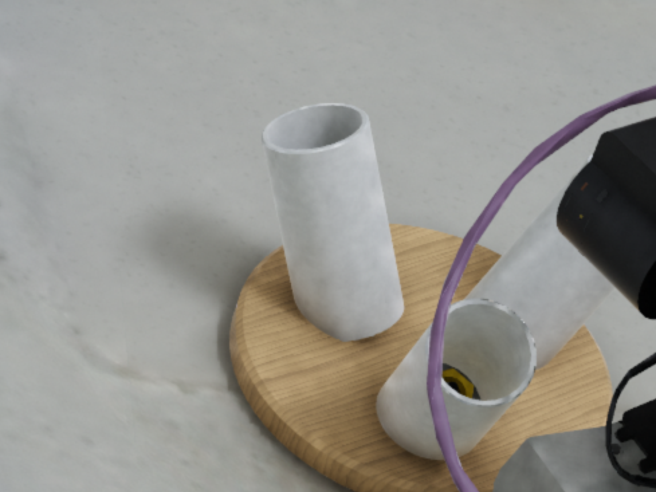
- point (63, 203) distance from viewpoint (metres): 1.89
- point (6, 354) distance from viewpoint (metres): 1.80
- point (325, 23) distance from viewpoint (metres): 2.05
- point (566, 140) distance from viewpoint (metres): 1.70
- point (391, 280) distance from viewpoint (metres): 1.84
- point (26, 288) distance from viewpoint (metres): 1.83
